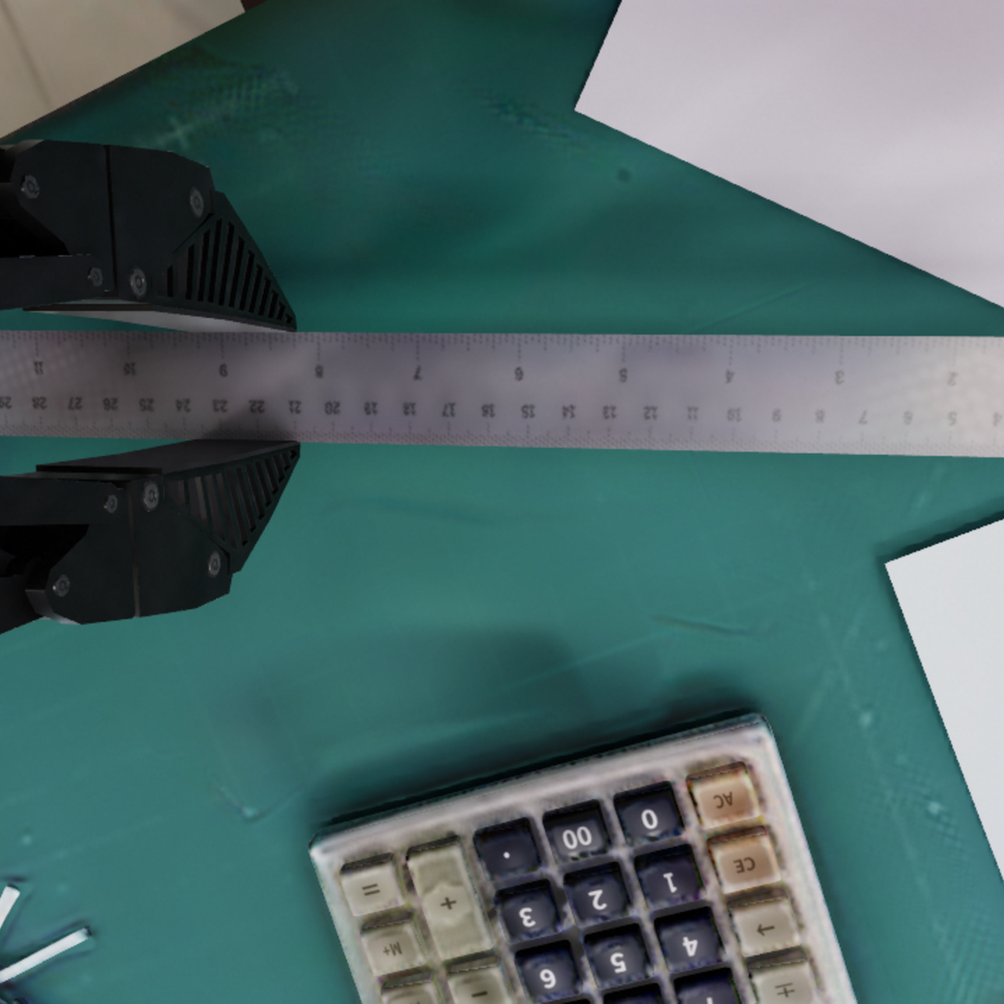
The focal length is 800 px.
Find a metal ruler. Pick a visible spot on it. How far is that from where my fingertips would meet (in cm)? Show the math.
Where the fingertips would meet: at (246, 386), depth ~ 20.6 cm
Metal ruler: at (13, 374), depth ~ 21.0 cm
Ahead = object depth - fingertip depth = 21.0 - 20.6 = 0.4 cm
Right of the fingertips ~ -6.3 cm
Down from the fingertips ~ -0.4 cm
Distance = sqrt(ahead**2 + right**2 + down**2) = sqrt(0.4**2 + (-6.3)**2 + (-0.4)**2) = 6.3 cm
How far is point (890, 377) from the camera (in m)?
0.187
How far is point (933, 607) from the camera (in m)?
0.241
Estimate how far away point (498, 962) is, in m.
0.258
